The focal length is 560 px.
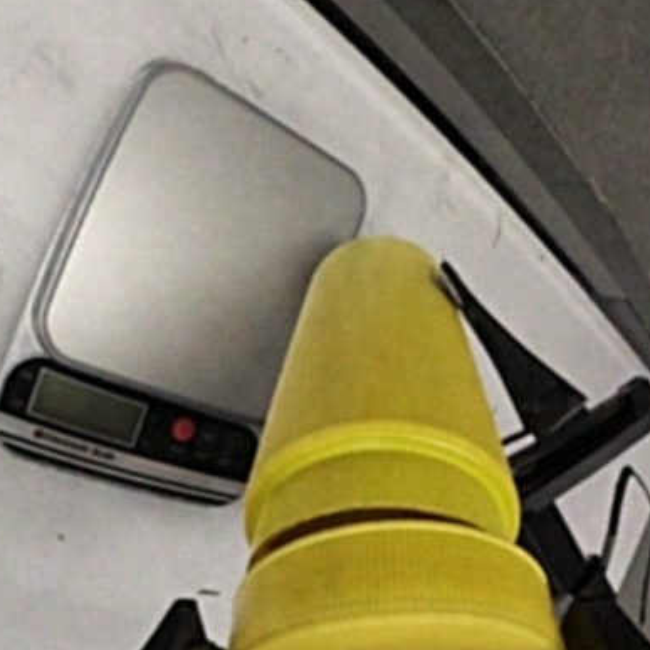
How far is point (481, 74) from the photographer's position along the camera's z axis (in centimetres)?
28.1

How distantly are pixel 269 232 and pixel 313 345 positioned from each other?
12.5cm

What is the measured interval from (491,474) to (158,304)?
173 mm

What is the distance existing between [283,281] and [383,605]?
0.699 ft

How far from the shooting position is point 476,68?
10.91 inches

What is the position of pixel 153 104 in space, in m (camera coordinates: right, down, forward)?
(-0.076, -0.093, 0.221)

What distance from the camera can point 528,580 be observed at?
84 millimetres

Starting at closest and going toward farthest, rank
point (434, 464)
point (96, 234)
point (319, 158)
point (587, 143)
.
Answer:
1. point (434, 464)
2. point (96, 234)
3. point (319, 158)
4. point (587, 143)

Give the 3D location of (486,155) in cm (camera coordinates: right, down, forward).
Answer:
(12.1, -12.6, 39.0)

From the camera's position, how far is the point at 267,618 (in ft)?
0.259

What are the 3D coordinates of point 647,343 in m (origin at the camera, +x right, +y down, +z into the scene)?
(0.399, 0.033, 0.615)

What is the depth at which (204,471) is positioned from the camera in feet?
0.924

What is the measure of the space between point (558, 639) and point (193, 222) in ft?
0.705

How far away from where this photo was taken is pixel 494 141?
0.368 metres

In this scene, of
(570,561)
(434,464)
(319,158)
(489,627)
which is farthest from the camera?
(319,158)

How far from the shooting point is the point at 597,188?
337mm

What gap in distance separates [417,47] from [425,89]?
4.2cm

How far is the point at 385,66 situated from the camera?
0.364 metres

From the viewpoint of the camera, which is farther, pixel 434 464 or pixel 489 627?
pixel 434 464

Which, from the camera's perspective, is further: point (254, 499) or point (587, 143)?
point (587, 143)

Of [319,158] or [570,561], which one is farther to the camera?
[319,158]

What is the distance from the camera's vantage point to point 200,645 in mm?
83

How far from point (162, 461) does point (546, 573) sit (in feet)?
0.606
